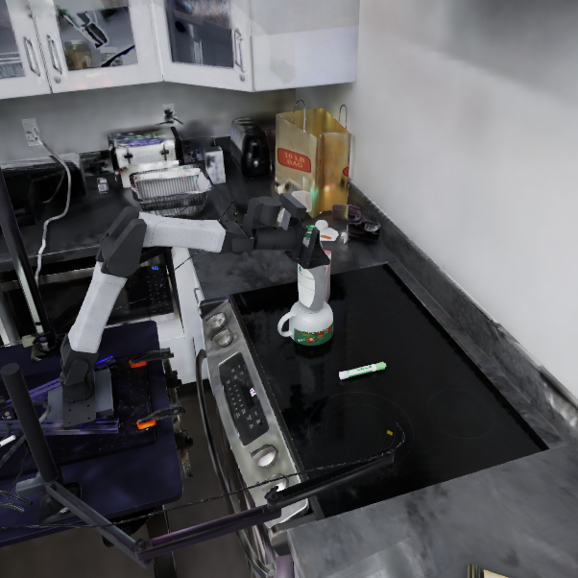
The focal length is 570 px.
[request] Tell me how far into the scene the aluminum foil tray at (188,187) sits, measured from the camera. [feet] Number only.
[reply] 7.6
[request] For this image, determine the depth of the white green cup at (303,333). [feet] Number only.
[reply] 4.9
[request] Pick the nearer of the plastic bottle at (311,283) and the black toaster at (251,154).
[reply] plastic bottle
[request] In this picture, how far from the camera is pixel (290,548) in feet? Number only.
[reply] 3.5
[request] Along the viewing direction, how far away is the paper bag at (307,135) in feet? Number only.
[reply] 6.5
